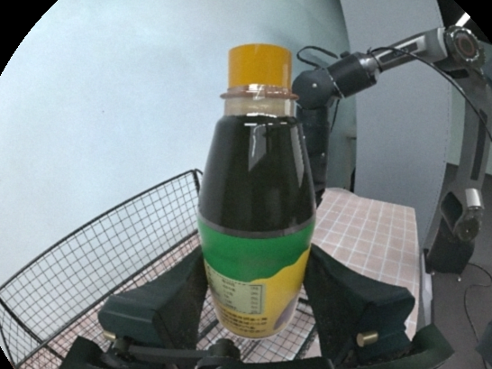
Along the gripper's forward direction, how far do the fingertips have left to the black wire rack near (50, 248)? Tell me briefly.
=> Close to 2 cm.
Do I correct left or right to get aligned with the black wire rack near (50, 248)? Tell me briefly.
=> For the black wire rack near (50, 248), it's left.
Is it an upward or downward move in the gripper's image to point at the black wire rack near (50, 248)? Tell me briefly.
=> It has to go down to point at the black wire rack near (50, 248).
